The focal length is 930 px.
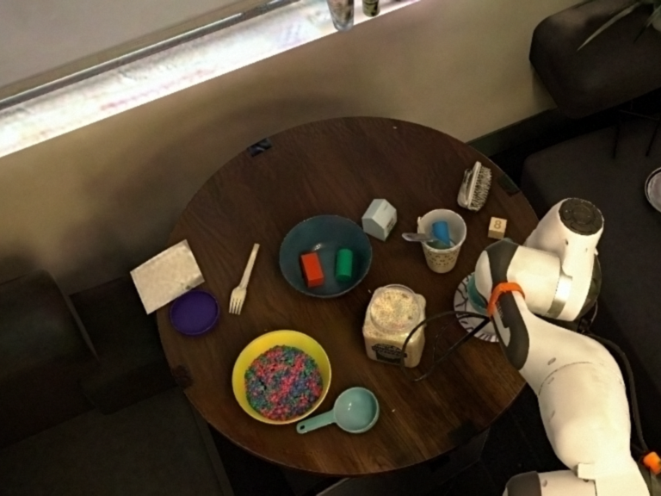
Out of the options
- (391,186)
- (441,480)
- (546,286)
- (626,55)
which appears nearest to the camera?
(546,286)

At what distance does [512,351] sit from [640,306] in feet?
4.505

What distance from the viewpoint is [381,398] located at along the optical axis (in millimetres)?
1678

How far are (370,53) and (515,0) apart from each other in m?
0.439

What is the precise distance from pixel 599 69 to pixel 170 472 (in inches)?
62.18

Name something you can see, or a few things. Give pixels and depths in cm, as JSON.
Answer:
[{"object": "white rectangular sheet", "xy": [185, 275], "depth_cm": 183.4}, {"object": "patterned paper cup", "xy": [441, 263], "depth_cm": 174.2}]

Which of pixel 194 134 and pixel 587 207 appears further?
pixel 194 134

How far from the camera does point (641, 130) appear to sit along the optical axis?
2735mm

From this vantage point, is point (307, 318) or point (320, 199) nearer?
point (307, 318)

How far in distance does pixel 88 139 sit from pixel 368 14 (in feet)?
2.524

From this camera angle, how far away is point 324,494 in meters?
2.028

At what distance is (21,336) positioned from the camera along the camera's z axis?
2206 mm

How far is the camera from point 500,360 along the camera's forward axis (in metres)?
1.691

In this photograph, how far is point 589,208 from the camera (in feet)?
4.515

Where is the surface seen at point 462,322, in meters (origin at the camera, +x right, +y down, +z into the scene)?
(0.242, 0.136, 1.695)

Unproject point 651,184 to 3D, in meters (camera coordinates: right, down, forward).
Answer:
(0.912, -0.180, 2.611)

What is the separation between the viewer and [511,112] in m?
3.019

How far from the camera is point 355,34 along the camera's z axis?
2406 millimetres
